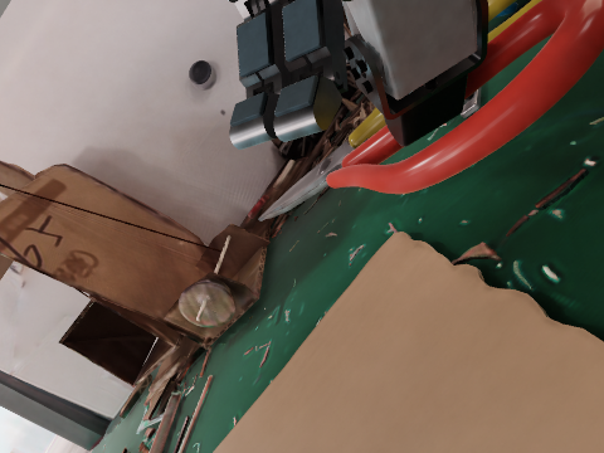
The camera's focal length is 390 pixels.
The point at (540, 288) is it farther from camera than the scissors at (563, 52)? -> Yes.
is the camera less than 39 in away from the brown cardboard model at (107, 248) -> Yes.
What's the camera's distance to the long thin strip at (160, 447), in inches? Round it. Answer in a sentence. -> I'd say 14 in.
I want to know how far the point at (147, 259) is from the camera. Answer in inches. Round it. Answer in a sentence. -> Its depth is about 18 in.
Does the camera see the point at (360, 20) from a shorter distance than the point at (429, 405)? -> Yes.
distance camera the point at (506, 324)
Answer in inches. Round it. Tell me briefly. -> Looks like 5 in.
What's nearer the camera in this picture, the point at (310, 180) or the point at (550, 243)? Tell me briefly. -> Should be the point at (550, 243).
